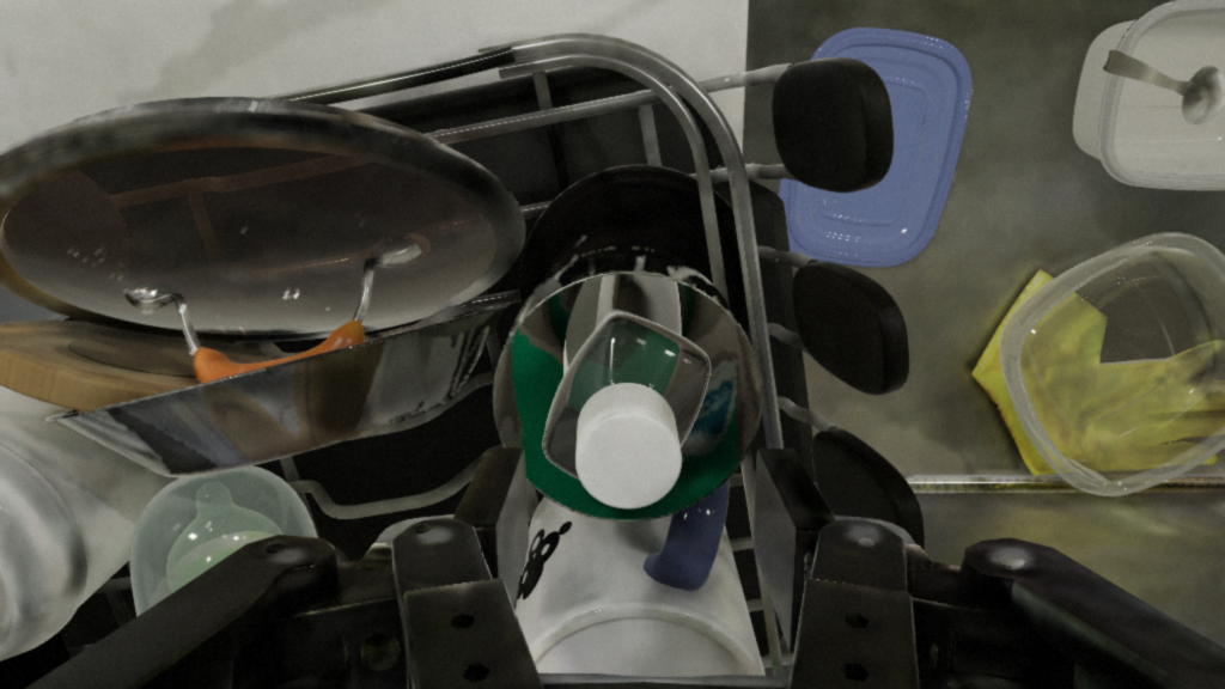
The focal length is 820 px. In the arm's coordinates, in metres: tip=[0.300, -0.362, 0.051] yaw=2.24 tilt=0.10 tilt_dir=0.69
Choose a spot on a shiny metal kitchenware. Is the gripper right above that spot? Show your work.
Shiny metal kitchenware: pixel (181, 425)
Spot straight below the gripper: (635, 466)
Gap right in the picture ≈ -0.111 m
Gap up in the picture ≈ -0.003 m
Picture right, in the arm's axes = (cos(yaw), sin(yaw)) = (cos(2.24), sin(2.24)) = (-0.620, 0.784)
Picture up, in the arm's axes = (-sin(yaw), cos(yaw)) = (-0.784, -0.620)
Move = gap right × picture right + gap up × picture up = -0.111 × (-0.620, 0.784) + (-0.003) × (-0.784, -0.620) = (0.071, -0.085) m
Goal = tip + move = (0.300, -0.362) + (0.071, -0.085) = (0.371, -0.447) m
Length of the move = √(0.071² + (-0.085)²) = 0.111 m
Lined up (within 0.02 m)? 0.111 ≥ 0.02, so no
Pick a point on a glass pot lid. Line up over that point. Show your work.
Glass pot lid: pixel (248, 217)
Spot straight below the gripper: (635, 466)
Gap right in the picture ≈ -0.097 m
Gap up in the picture ≈ 0.045 m
Picture right, in the arm's axes = (cos(yaw), sin(yaw)) = (cos(2.24), sin(2.24)) = (-0.620, 0.784)
Picture up, in the arm's axes = (-sin(yaw), cos(yaw)) = (-0.784, -0.620)
Move = gap right × picture right + gap up × picture up = -0.097 × (-0.620, 0.784) + 0.045 × (-0.784, -0.620) = (0.025, -0.104) m
Goal = tip + move = (0.300, -0.362) + (0.025, -0.104) = (0.325, -0.466) m
Length of the move = √(0.025² + (-0.104)²) = 0.107 m
Lined up already (within 0.02 m)? 0.107 ≥ 0.02, so no
